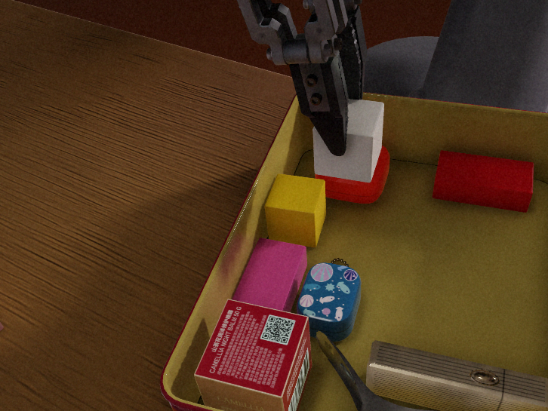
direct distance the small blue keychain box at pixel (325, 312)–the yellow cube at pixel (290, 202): 7.6 cm
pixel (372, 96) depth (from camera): 40.0 cm
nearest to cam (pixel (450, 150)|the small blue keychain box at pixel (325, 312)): The small blue keychain box at pixel (325, 312)
